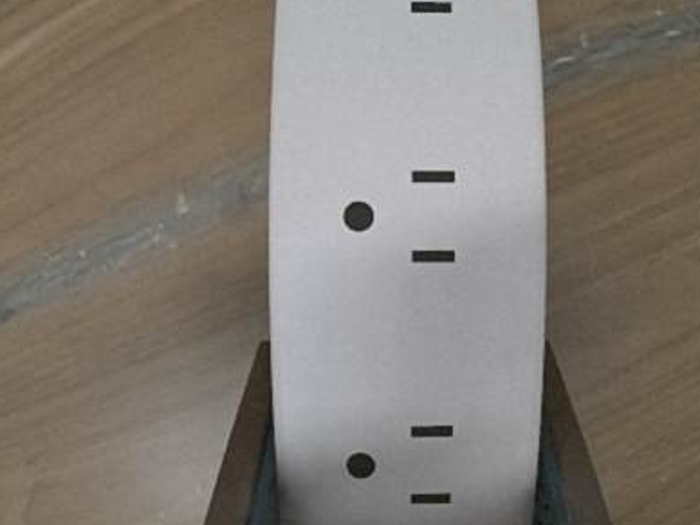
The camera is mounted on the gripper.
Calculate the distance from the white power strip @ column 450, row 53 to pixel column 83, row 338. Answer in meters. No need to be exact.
around 0.18 m

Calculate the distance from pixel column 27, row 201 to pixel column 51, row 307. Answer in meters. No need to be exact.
around 0.04 m

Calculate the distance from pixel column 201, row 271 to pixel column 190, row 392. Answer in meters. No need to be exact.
around 0.04 m

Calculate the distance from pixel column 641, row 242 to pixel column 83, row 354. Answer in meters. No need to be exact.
around 0.21 m

